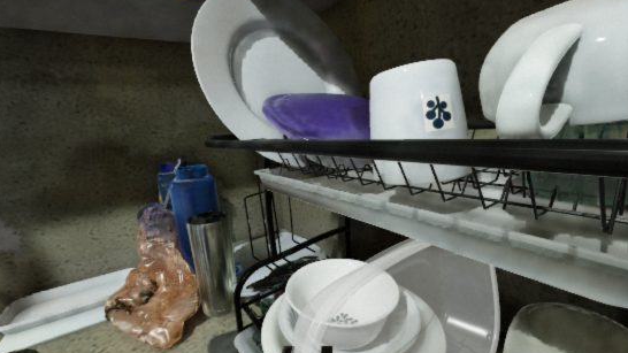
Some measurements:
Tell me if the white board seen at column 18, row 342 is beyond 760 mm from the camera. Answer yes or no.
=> No
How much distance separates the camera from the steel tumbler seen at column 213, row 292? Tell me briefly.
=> Estimated at 495 mm.
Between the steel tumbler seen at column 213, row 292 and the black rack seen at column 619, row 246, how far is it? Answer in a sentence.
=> I get 525 mm.
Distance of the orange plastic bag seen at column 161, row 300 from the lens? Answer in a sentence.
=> It's 492 mm away.
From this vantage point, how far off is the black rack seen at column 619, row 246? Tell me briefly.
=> Approximately 173 mm.
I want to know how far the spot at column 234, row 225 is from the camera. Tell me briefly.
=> Roughly 835 mm from the viewpoint.
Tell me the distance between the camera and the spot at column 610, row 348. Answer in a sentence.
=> It's roughly 213 mm from the lens.
